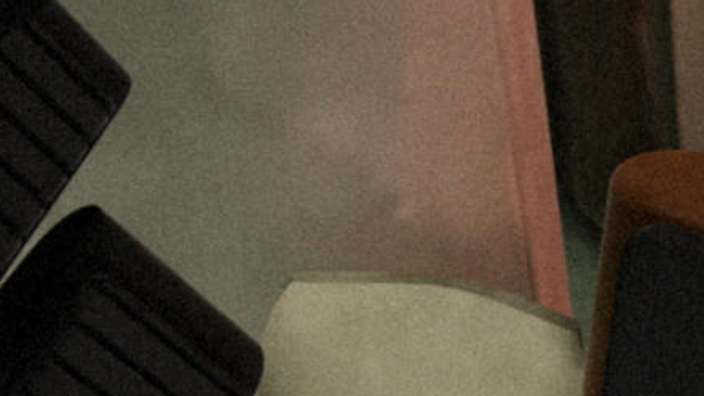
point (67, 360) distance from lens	89 millimeters
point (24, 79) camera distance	86 millimeters
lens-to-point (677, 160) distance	98 millimeters
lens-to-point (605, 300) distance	98 millimeters
